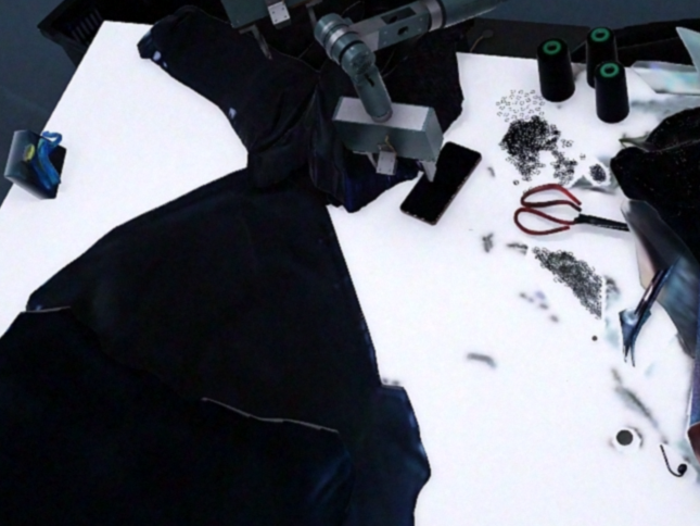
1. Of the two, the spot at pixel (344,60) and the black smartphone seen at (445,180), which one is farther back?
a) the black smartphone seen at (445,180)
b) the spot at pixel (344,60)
a
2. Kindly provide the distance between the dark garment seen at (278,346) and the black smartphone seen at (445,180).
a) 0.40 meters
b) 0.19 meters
a
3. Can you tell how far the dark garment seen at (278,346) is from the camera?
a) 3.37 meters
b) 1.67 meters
b
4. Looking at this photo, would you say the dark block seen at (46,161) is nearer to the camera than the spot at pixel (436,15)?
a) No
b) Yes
a
